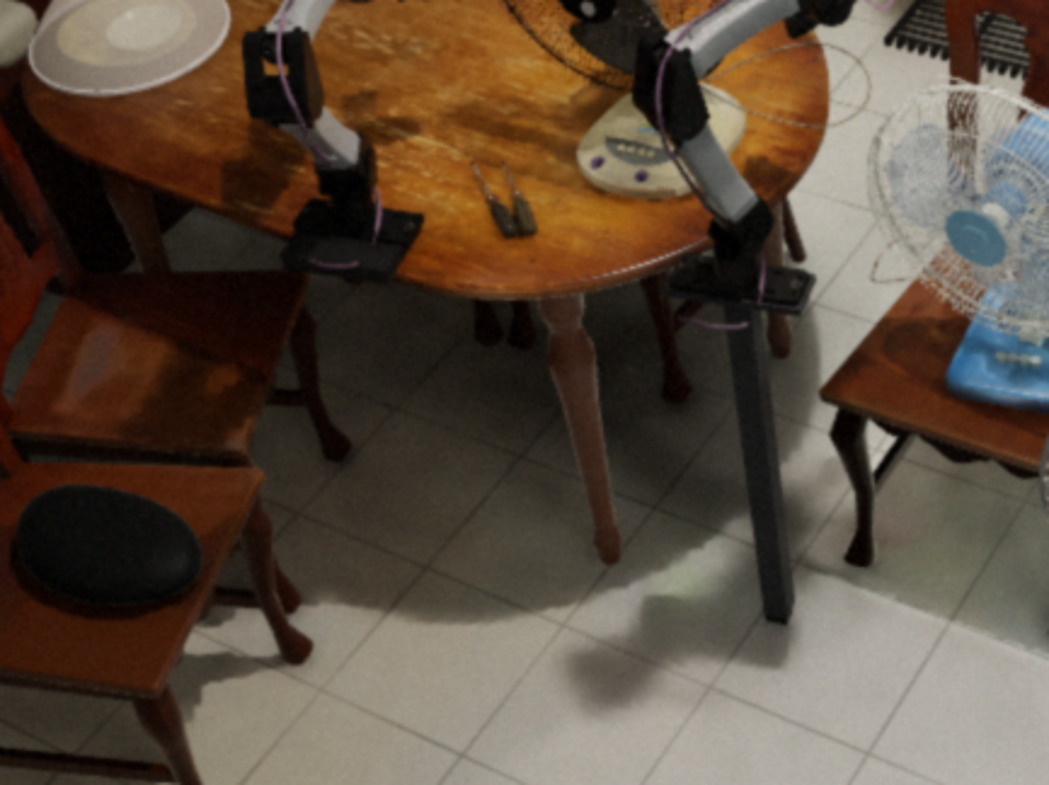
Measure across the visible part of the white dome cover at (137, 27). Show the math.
Actual size ~ 32.5 cm
Edges: (38, 27), (230, 27)
Size in pixels = 230 - 38 = 192 px
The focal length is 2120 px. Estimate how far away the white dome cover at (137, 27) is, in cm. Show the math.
Depth = focal length * actual size / size in pixels = 2120 * 32.5 / 192 = 358.9 cm
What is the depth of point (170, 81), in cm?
365.4
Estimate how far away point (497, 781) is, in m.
3.401
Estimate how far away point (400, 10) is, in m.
3.751
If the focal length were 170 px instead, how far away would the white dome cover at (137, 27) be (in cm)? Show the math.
Depth = focal length * actual size / size in pixels = 170 * 32.5 / 192 = 28.8 cm
